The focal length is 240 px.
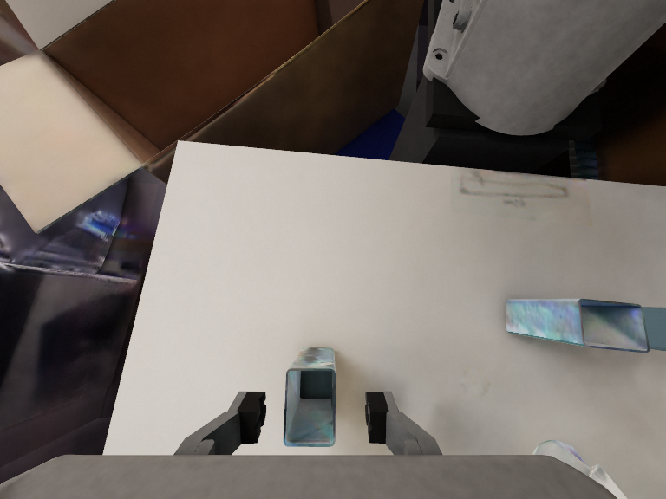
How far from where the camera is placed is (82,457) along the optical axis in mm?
88

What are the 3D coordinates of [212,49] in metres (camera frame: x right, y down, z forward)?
(-0.287, -0.478, 0.578)

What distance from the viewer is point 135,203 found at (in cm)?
93.7

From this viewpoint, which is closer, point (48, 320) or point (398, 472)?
point (398, 472)

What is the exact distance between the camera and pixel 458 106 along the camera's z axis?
246 millimetres

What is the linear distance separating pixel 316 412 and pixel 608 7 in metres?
0.333

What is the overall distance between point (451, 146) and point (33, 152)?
57.0 cm

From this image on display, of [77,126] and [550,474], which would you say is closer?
[550,474]

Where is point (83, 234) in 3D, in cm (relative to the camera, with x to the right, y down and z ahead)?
(-80.8, -4.9, 78.4)

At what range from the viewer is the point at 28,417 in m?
0.576

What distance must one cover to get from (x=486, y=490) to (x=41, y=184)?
0.547 metres

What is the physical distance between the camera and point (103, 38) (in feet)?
1.467

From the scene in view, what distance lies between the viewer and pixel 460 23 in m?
0.232

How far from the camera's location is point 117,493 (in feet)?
0.248

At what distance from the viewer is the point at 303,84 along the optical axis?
0.425m

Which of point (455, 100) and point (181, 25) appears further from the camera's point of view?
point (181, 25)

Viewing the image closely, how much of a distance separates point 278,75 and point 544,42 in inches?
13.28
